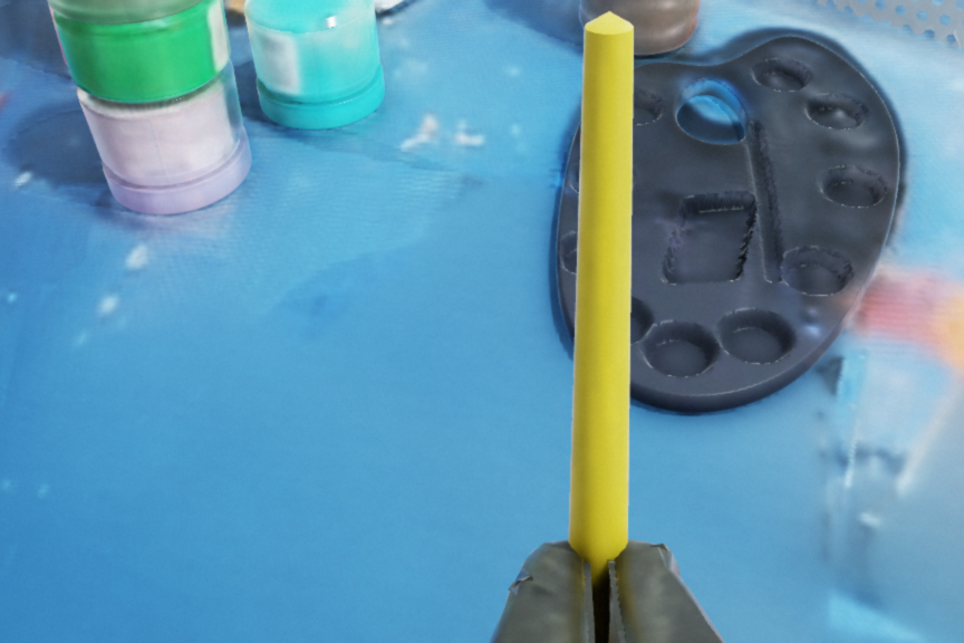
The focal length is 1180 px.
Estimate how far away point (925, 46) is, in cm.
60.8
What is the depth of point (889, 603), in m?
0.37
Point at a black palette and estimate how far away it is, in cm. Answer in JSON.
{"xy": [749, 232], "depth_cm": 48.6}
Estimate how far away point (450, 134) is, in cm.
55.2
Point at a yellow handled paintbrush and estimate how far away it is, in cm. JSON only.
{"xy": [609, 160], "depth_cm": 7.9}
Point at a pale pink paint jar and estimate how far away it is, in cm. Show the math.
Location: (177, 151)
Edges: (100, 156), (244, 127)
Size in the image = √((244 - 100)² + (156 - 127)²) = 147 px
True size ≈ 6.0 cm
Depth = focal length · true size / size in the image = 1180 · 6.0 / 147 = 48.2 cm
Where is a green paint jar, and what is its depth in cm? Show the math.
Location: (132, 64)
Edges: (65, 59), (229, 47)
Size in the image = √((229 - 65)² + (59 - 47)²) = 164 px
True size ≈ 6.3 cm
Depth = focal length · true size / size in the image = 1180 · 6.3 / 164 = 45.3 cm
